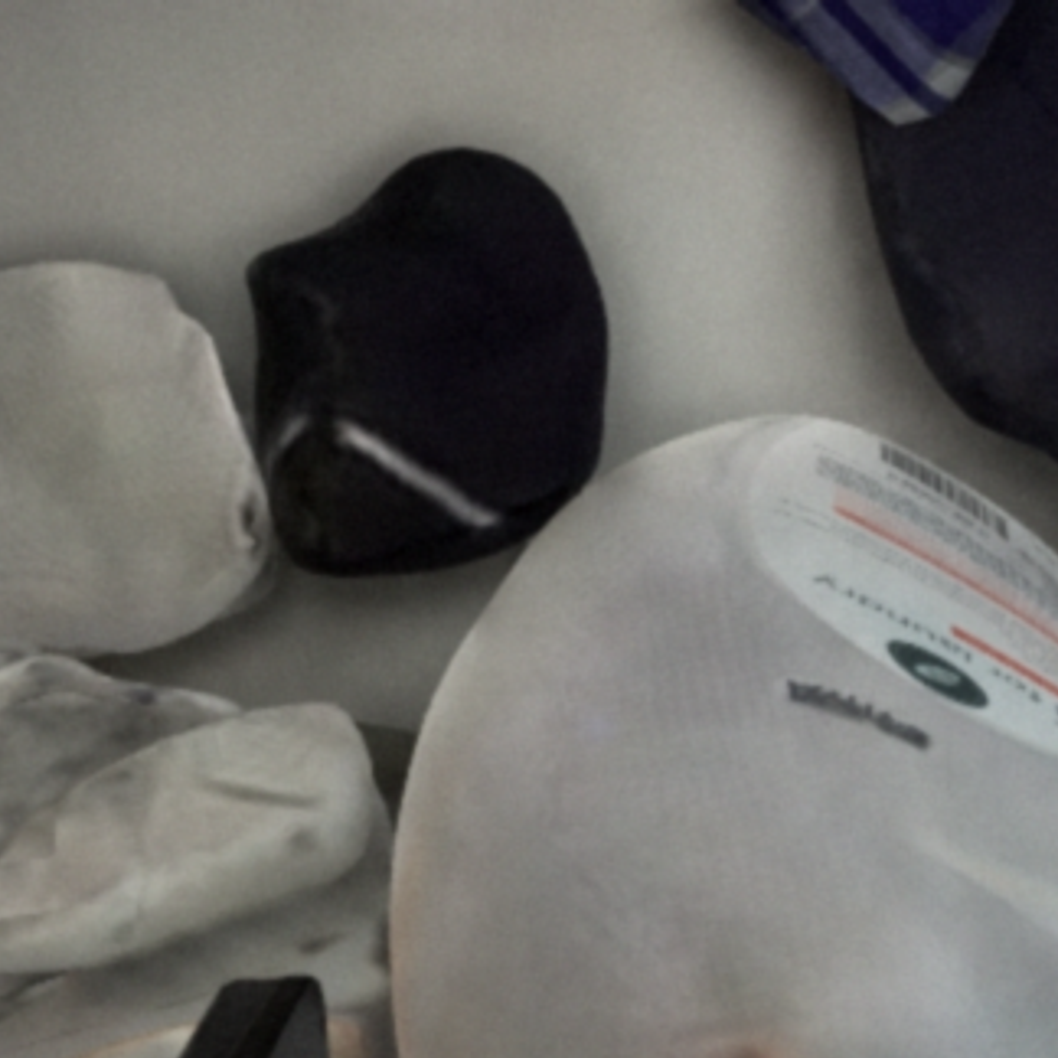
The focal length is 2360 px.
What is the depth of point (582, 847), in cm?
30.3
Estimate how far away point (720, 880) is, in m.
0.291
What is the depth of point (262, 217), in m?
0.485
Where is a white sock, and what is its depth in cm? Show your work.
Location: (63, 465)
Opposite edges: (14, 267), (89, 655)
Size in the image = sqrt((89 - 14)**2 + (655 - 267)**2) = 395 px
Physical size ~ 8.0 cm
Distance = focal length * physical size / size in the image = 2360 * 8.0 / 395 = 47.8 cm
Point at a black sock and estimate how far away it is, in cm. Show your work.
Location: (400, 344)
Opposite edges: (413, 157), (447, 567)
Size in the image = sqrt((447 - 413)**2 + (567 - 157)**2) = 411 px
Physical size ~ 8.1 cm
Distance = focal length * physical size / size in the image = 2360 * 8.1 / 411 = 46.5 cm
